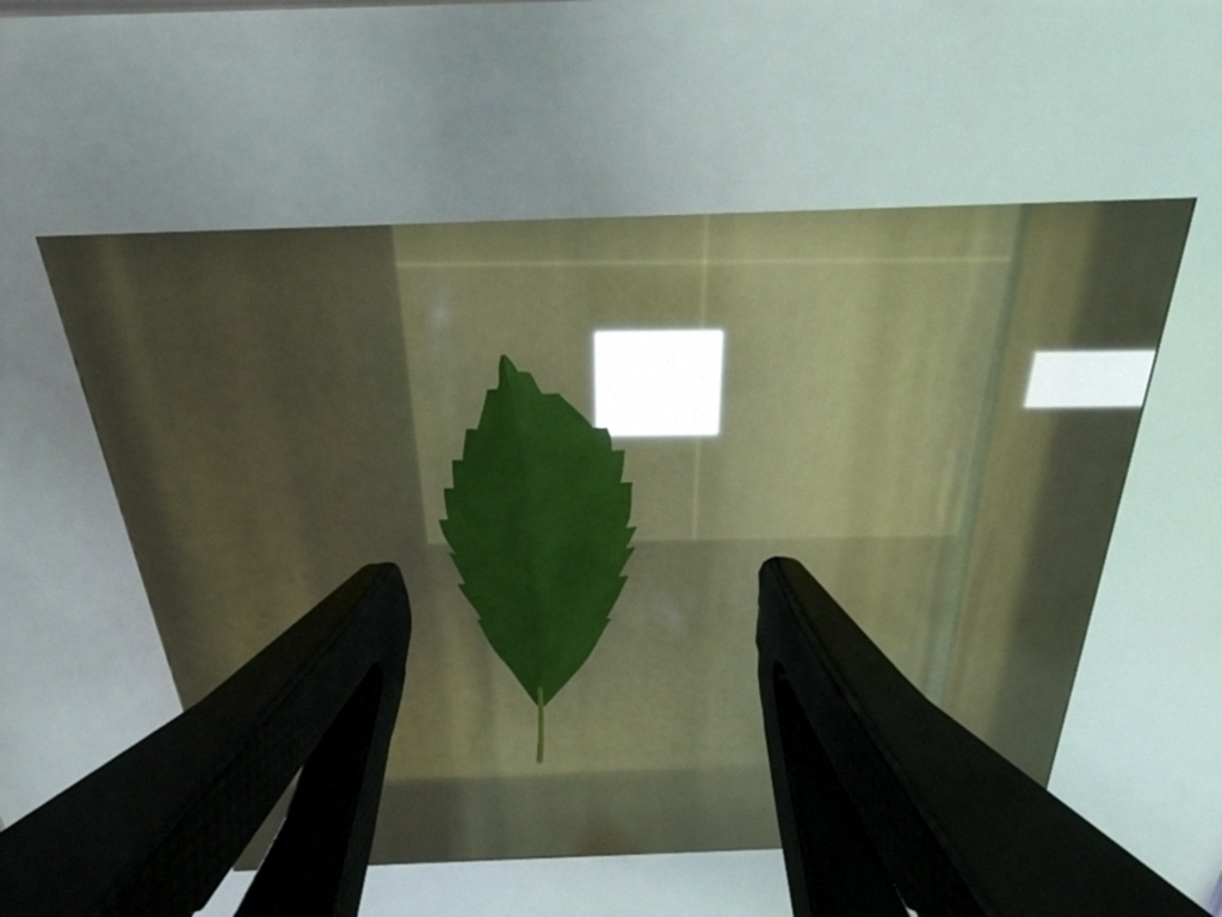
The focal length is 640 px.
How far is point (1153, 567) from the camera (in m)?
0.134
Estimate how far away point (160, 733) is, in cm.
6.1
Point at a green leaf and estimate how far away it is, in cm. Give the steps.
Location: (553, 534)
Edge pixels: (439, 521), (614, 603)
Apparent size = sqrt((614 - 439)^2 + (603 - 521)^2) = 193 px
True size: about 3.9 cm
Depth = focal length * true size / apparent size = 640 * 3.9 / 193 = 12.9 cm
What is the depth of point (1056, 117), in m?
0.106
